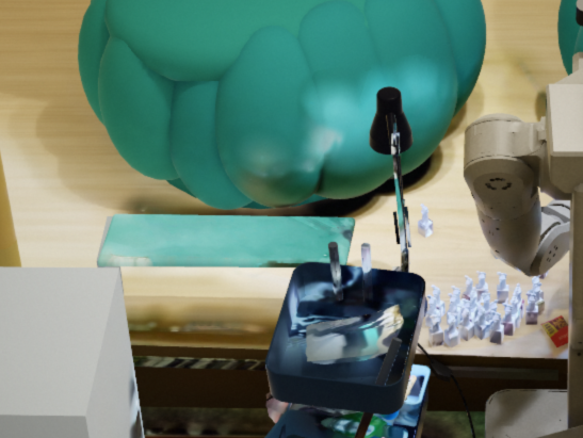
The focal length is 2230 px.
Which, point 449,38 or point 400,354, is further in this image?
point 449,38

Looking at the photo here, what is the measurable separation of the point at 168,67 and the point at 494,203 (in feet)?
3.46

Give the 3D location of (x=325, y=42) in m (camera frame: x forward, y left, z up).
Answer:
(4.609, -0.070, 0.366)

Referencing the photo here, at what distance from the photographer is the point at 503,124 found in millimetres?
3770

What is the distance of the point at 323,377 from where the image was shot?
13.072 ft

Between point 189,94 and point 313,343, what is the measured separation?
87.5 centimetres

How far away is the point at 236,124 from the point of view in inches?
181.69

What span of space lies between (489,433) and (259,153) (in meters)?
0.77

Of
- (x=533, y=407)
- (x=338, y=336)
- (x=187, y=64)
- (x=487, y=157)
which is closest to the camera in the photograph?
(x=487, y=157)

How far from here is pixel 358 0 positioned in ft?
15.38

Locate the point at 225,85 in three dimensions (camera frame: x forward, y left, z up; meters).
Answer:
(4.626, 0.137, 0.276)

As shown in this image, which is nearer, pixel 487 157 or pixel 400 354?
pixel 487 157

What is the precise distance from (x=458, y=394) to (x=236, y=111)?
756 millimetres

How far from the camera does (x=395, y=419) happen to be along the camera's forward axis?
4.17 meters

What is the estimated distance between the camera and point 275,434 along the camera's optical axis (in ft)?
13.45

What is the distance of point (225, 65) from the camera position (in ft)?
15.17

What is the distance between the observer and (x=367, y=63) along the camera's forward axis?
182.60 inches
